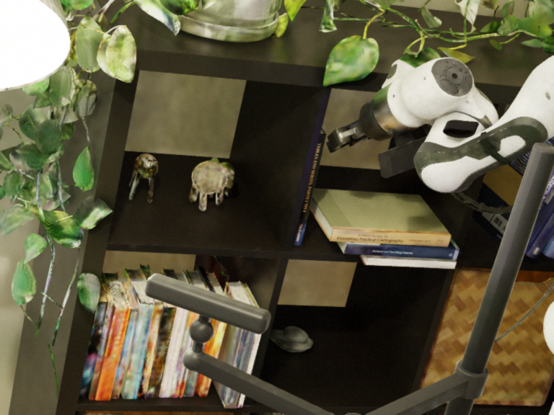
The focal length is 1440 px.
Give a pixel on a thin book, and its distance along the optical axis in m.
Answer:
[401,261], 2.730 m

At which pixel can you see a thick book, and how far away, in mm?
[410, 214], 2790 mm

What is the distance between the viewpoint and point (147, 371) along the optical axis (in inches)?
108.18

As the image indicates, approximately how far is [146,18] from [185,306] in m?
0.78

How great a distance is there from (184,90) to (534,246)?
771 millimetres

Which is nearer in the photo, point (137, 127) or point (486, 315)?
point (486, 315)

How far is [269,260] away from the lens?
9.017 ft

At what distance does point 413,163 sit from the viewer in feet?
8.04

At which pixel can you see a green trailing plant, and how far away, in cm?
(55, 194), 262.3 cm

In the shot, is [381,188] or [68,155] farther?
[381,188]

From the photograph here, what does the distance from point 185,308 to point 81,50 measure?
2.191 feet

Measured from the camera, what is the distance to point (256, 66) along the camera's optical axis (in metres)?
2.48

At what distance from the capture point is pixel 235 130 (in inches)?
117.19

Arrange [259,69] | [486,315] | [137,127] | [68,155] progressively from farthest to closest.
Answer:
1. [137,127]
2. [68,155]
3. [259,69]
4. [486,315]

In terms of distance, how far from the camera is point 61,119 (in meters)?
2.54

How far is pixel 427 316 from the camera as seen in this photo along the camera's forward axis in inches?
113.74

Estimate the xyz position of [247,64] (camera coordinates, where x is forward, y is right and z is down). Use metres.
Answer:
(2.474, -0.051, -0.246)

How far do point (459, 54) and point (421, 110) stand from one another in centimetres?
40.4

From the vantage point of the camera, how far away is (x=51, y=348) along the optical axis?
2776 mm

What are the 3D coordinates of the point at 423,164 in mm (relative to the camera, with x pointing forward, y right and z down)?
(2326, 236, -69)
